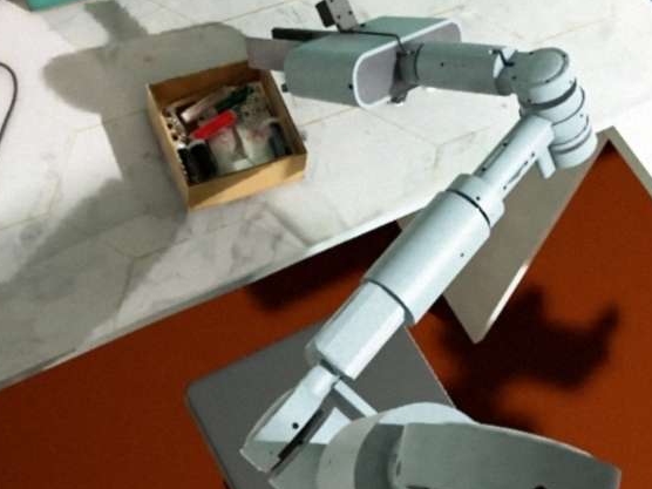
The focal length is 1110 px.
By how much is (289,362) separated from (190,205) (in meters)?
0.407

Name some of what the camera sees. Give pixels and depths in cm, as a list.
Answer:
- open rectangular box (235,73): 113.6 cm

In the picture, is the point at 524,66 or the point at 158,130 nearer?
the point at 524,66

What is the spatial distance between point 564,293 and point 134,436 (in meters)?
0.812

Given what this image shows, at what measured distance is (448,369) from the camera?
76.66 inches

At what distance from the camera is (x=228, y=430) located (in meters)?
1.388

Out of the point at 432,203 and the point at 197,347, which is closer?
the point at 432,203

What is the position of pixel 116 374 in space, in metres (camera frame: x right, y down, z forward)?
(-0.348, 0.217, 1.880)

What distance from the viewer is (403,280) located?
814mm

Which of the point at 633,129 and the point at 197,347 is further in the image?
the point at 197,347

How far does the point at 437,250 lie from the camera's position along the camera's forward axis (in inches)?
32.52

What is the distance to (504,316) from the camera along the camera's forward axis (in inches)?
78.98

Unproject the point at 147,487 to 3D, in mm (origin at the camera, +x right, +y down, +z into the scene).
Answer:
(-285, 388, 1802)

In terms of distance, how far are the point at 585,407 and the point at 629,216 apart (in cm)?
41.3

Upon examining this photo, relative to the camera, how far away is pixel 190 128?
1.139 metres

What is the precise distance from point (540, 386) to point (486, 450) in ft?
5.276

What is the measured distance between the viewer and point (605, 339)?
200.7 cm

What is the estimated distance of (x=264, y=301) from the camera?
1967 mm
